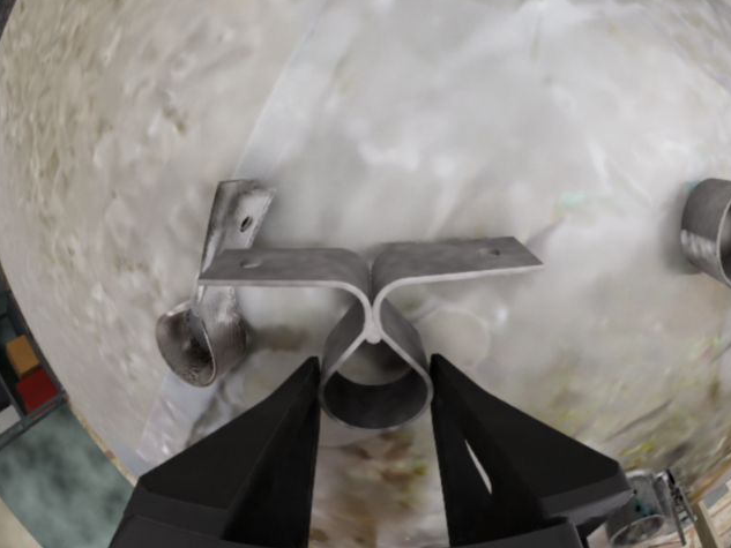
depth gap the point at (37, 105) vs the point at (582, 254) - 2 inches.
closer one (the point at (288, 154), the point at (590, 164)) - The point at (590, 164).
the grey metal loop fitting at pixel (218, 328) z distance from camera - 5 inches.
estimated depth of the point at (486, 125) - 4 inches.
